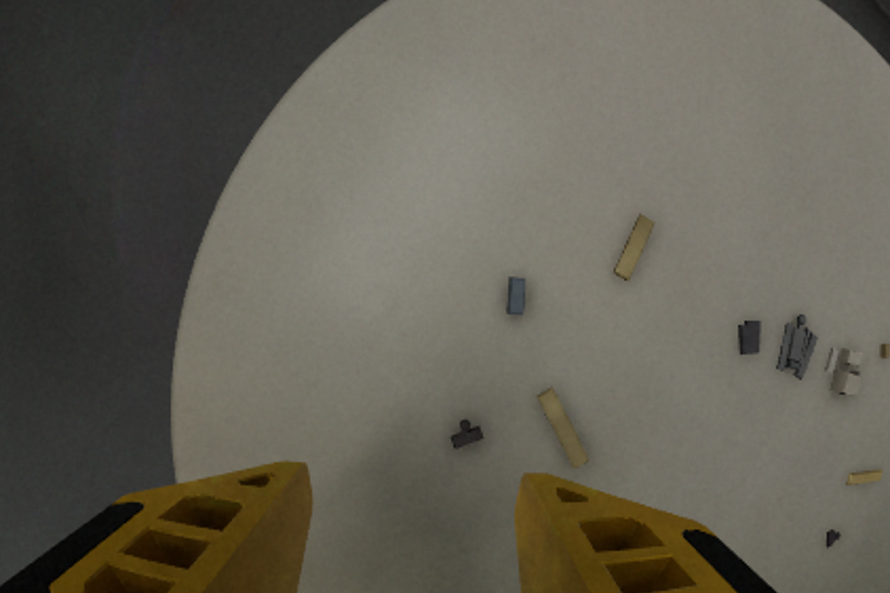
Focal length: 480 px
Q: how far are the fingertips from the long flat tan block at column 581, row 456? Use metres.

About 0.208 m

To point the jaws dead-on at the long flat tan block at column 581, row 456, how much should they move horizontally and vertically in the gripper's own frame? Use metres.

0.092 m to the right; 0.124 m down

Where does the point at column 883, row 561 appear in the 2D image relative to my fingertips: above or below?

Below

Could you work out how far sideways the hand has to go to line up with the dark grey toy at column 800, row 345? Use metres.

0.261 m to the right

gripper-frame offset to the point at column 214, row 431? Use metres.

0.132 m to the left; 0.114 m down; 0.142 m forward

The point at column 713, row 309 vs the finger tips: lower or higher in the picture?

Higher

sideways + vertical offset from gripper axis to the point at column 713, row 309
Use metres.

0.183 m to the right; 0.045 m down

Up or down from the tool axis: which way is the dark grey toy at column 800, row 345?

Down

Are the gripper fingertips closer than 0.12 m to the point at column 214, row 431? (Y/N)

N

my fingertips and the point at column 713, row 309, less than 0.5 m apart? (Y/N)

Y

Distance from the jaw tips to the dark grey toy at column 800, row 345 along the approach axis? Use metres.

About 0.169 m

